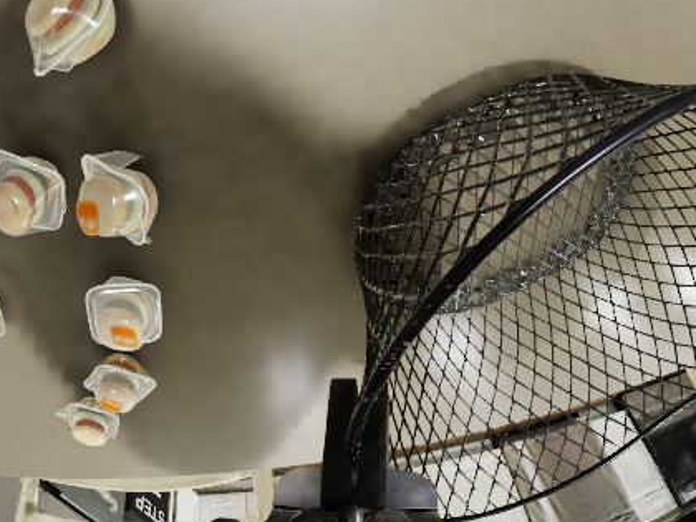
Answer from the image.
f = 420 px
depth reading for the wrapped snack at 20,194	5.0 in
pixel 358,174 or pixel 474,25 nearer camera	pixel 474,25
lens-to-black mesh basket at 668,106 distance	2.0 in
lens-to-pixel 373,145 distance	6.7 in
